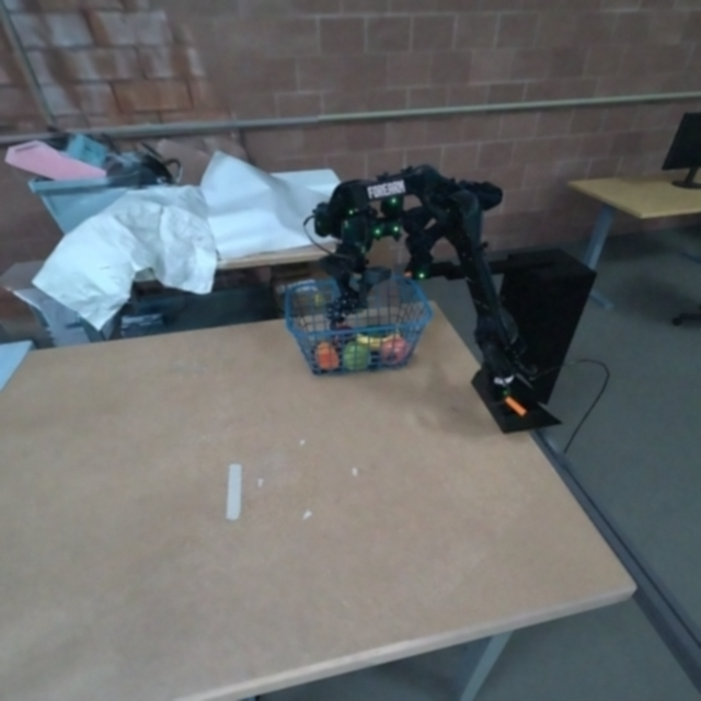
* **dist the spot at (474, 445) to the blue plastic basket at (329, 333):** 40cm
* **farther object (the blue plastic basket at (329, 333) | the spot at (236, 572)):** the blue plastic basket at (329, 333)
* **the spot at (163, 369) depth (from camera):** 109cm
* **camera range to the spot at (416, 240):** 124cm
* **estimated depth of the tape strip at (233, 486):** 80cm
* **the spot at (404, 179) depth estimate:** 76cm
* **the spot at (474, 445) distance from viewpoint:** 87cm
